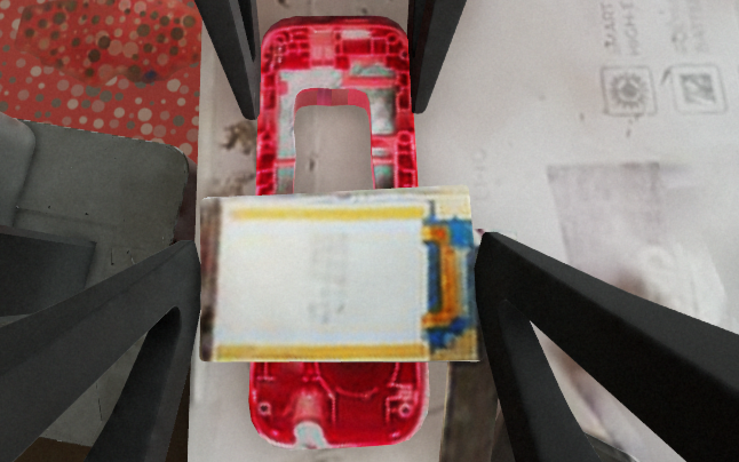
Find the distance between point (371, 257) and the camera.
around 3.6 inches
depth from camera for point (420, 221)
around 3.7 inches
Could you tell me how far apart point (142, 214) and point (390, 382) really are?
around 26.5 inches
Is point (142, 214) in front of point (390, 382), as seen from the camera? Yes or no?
no
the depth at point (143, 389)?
around 2.8 inches
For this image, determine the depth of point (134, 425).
around 2.7 inches
